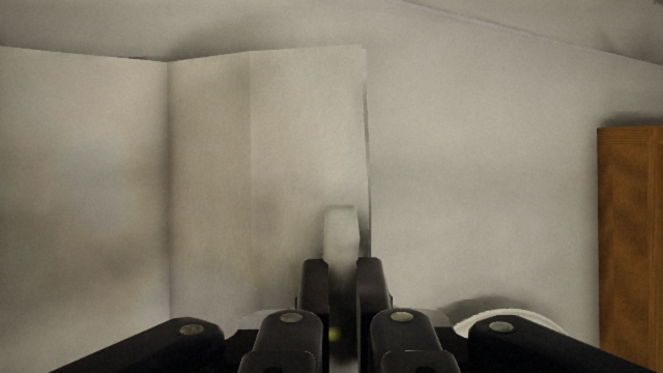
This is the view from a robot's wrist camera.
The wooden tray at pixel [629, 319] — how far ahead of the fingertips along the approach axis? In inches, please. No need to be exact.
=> ~6 in
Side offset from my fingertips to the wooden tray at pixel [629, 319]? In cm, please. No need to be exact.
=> 13 cm right
